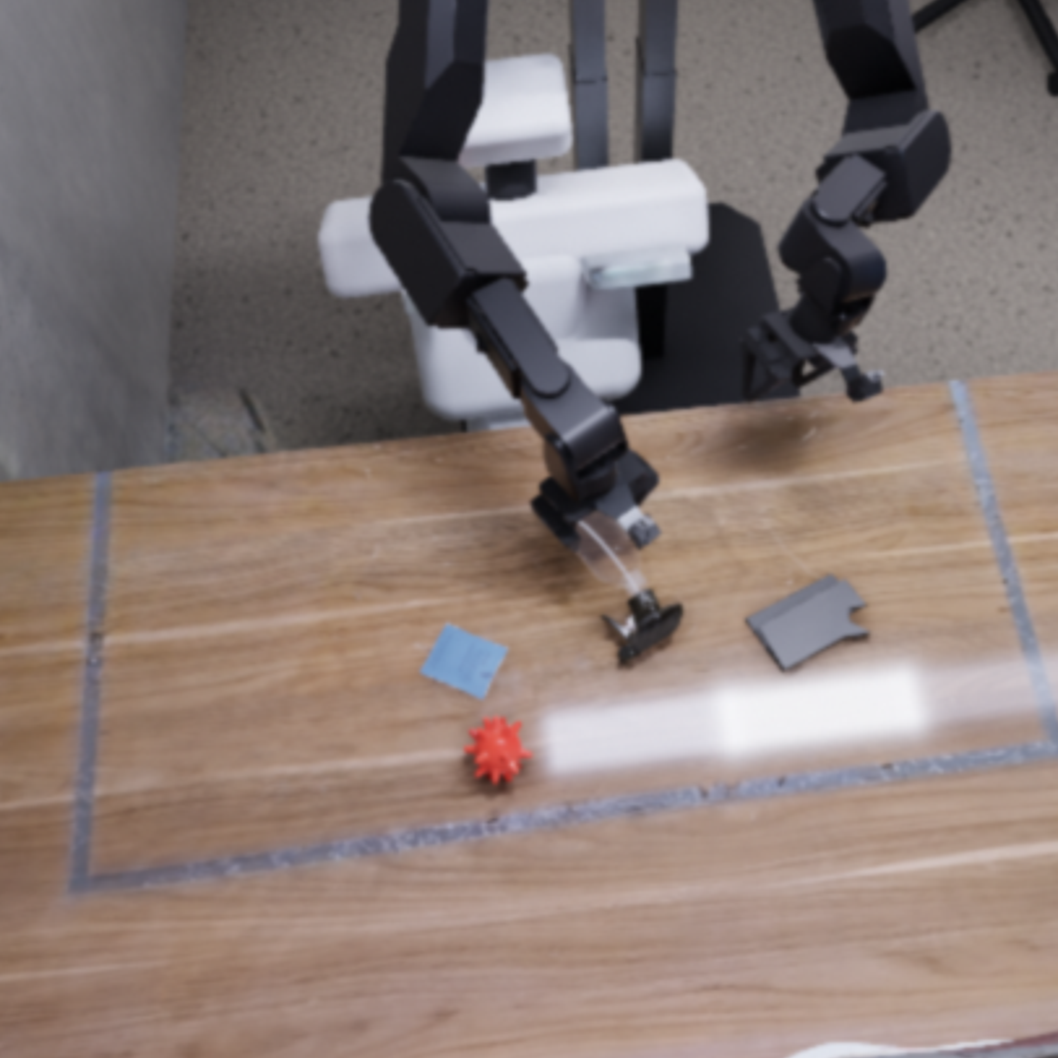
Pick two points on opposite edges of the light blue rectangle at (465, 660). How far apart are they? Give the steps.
Actual size: about 7.6 cm
Opposite edges: (432, 647), (494, 673)
Size in pixels = sqrt((494 - 432)^2 + (673 - 647)^2) = 67 px
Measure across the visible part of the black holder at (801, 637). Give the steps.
Actual size: about 12.2 cm
Opposite edges: (763, 647), (859, 599)
Size in pixels = sqrt((859 - 763)^2 + (647 - 599)^2) = 107 px
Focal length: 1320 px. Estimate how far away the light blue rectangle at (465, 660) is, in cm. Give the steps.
Depth = focal length * actual size / size in pixels = 1320 * 7.6 / 67 = 149.7 cm
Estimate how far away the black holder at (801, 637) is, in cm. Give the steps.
Depth = focal length * actual size / size in pixels = 1320 * 12.2 / 107 = 150.5 cm
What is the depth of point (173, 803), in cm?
139.7
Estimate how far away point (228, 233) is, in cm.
287.3
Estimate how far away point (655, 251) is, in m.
1.767
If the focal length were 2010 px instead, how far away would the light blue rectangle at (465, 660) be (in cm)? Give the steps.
Depth = focal length * actual size / size in pixels = 2010 * 7.6 / 67 = 228.0 cm
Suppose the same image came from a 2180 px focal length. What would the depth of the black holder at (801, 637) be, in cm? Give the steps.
Depth = focal length * actual size / size in pixels = 2180 * 12.2 / 107 = 248.6 cm
